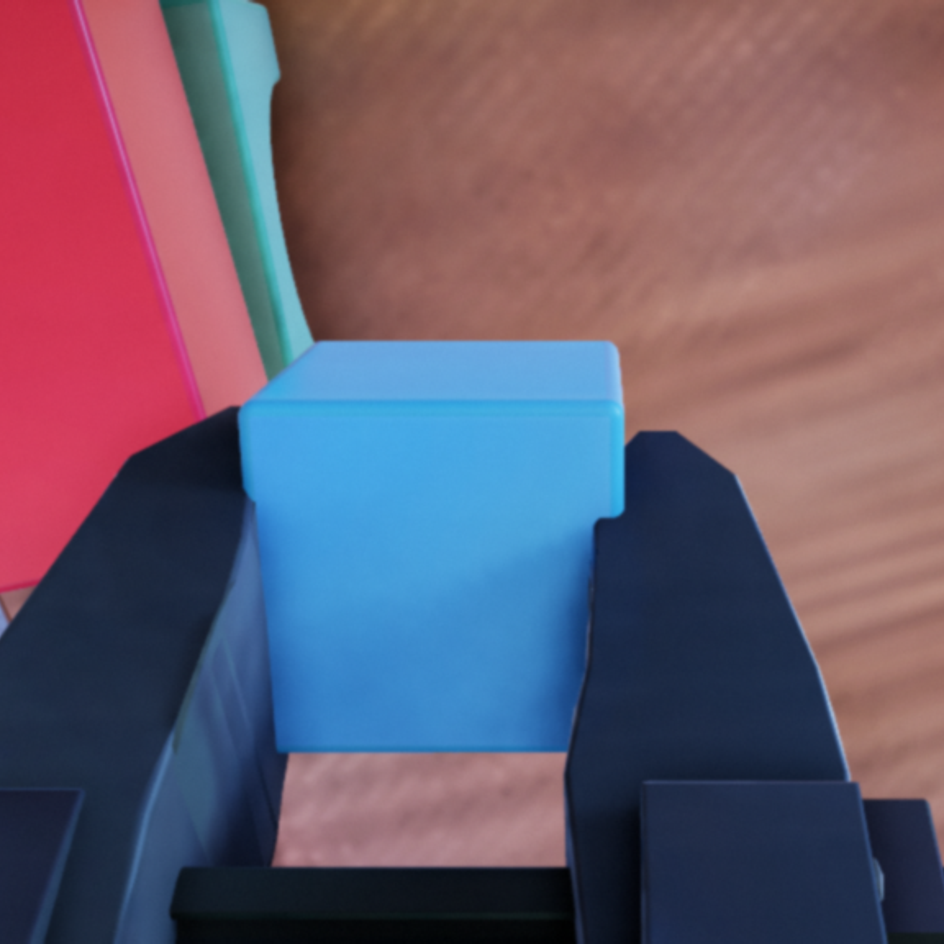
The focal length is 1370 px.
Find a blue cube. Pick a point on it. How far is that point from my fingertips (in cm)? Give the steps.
Where the fingertips would meet: pixel (452, 528), depth ≈ 12.0 cm
Blue cube: pixel (366, 540), depth ≈ 10.6 cm
Forward = object depth - fingertip depth = 10.6 - 12.0 = -1.4 cm
Right of the fingertips ≈ -0.5 cm
Down from the fingertips ≈ 0.0 cm
Straight-line distance = √(forward² + right² + down²) = √((-1.4)² + (-0.5)² + 0.0²) = 1.5 cm
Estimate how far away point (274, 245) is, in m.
0.171
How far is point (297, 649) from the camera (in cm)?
10.8
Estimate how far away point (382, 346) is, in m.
0.127
